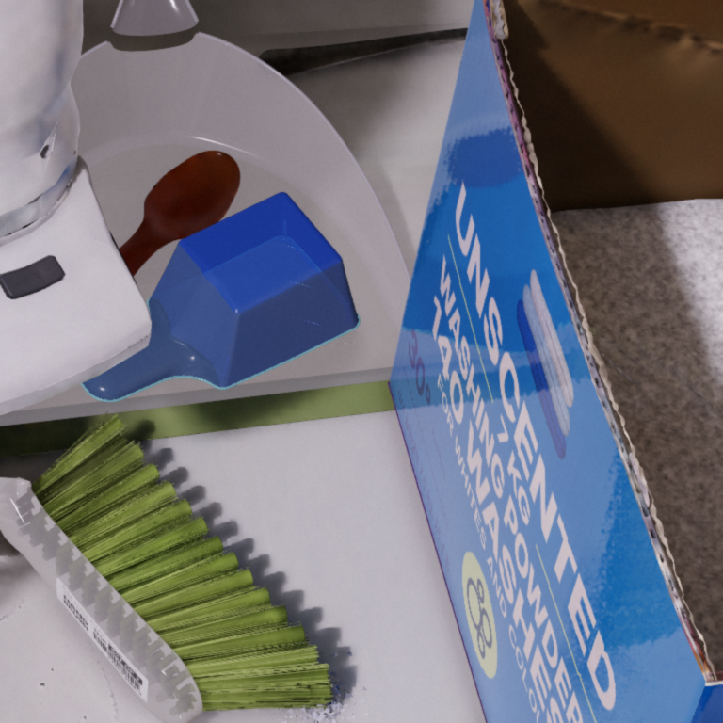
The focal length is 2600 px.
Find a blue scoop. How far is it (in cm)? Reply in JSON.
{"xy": [247, 253], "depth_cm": 108.8}
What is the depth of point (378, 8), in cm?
124.4
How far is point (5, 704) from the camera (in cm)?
100.6
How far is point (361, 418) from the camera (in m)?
1.101
